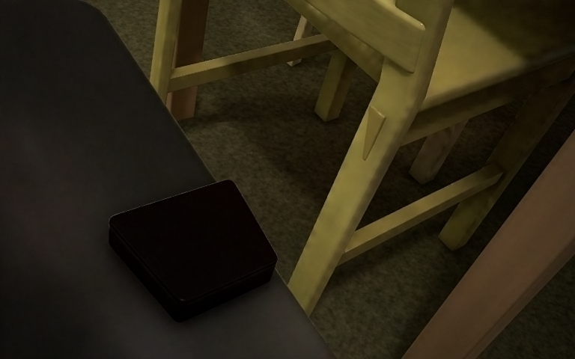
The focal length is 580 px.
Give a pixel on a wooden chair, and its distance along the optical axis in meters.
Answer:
[416,44], 0.447 meters

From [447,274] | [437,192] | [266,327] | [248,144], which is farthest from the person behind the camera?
[248,144]

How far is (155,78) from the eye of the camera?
0.841 m

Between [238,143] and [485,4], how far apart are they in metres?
0.540

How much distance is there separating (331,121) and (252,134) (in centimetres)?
17.7

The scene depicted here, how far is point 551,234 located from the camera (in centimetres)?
47.1

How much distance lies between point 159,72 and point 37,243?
534 mm

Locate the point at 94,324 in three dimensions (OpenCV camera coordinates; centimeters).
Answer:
(-9.9, 7.5, 30.1)

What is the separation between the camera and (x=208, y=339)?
1.014ft

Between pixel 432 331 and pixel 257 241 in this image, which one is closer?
pixel 257 241

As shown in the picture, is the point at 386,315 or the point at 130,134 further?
the point at 386,315

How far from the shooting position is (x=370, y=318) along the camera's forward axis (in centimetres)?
87.7

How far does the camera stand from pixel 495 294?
538 mm

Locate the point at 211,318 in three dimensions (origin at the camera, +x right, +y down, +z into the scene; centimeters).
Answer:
(-4.1, 7.6, 31.8)

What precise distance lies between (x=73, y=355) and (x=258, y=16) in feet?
3.979

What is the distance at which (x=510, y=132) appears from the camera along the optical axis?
839mm

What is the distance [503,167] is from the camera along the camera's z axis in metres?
0.867

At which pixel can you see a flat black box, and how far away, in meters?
[177,236], 0.323 meters

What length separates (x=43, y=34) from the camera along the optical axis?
456 mm
